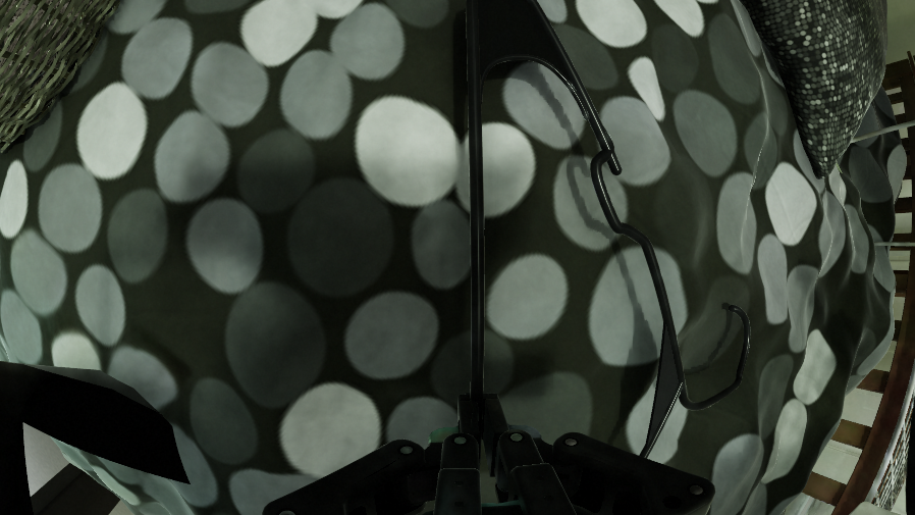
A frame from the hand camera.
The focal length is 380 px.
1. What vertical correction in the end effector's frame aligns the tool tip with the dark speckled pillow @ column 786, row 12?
Up by 28 cm.
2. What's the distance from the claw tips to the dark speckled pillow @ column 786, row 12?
42 cm.
